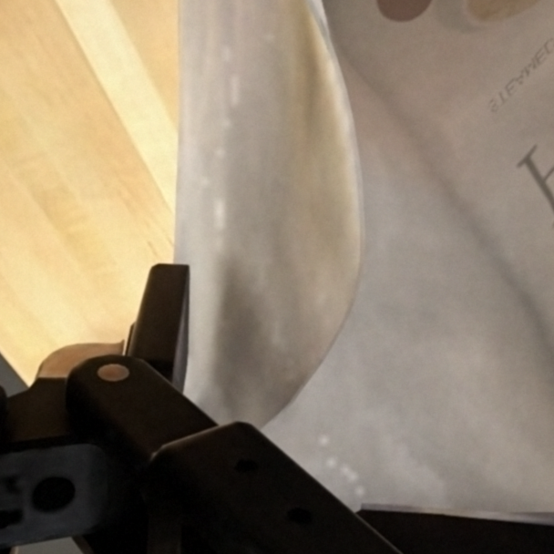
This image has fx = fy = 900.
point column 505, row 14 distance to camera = 224 millimeters.
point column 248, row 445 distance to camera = 94 millimeters.
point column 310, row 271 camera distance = 117 millimeters.
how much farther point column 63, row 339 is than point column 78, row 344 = 511 millimeters.
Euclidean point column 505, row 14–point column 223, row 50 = 88 millimeters.
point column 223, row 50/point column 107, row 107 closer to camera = Point column 223, row 50.
